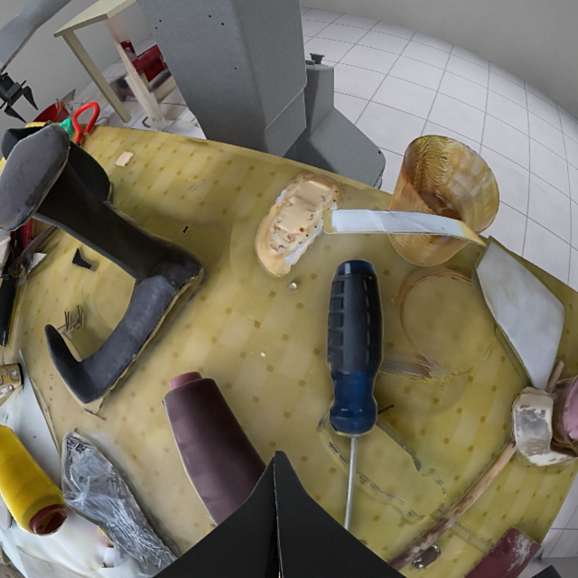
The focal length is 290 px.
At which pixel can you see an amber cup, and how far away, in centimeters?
(428, 230), 12.8 centimeters

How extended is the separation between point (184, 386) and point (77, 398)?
11.1 cm

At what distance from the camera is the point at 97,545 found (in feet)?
0.54

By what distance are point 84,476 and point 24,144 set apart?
0.23m

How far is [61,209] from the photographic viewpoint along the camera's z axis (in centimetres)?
10.2

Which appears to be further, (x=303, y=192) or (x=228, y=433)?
(x=303, y=192)

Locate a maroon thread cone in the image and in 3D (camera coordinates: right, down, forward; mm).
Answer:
(228, 482), at (-35, 114, 142)

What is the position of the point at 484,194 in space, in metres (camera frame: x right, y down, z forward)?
(0.137, -0.066, 0.163)

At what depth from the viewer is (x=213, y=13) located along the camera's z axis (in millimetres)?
230

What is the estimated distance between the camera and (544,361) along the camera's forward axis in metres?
0.17

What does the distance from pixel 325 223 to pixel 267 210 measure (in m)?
0.12

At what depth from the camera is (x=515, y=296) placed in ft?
0.61

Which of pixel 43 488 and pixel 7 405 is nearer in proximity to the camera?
pixel 43 488

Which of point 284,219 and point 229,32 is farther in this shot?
point 229,32

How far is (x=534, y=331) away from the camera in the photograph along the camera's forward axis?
177 mm

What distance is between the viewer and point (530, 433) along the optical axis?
141mm

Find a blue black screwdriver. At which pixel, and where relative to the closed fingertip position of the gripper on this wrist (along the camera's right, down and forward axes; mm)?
(359, 284), offset (48, -69, 84)

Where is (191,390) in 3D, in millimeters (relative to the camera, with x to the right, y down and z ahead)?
(-62, 64, 168)

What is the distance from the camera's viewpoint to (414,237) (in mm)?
176

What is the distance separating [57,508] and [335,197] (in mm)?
388
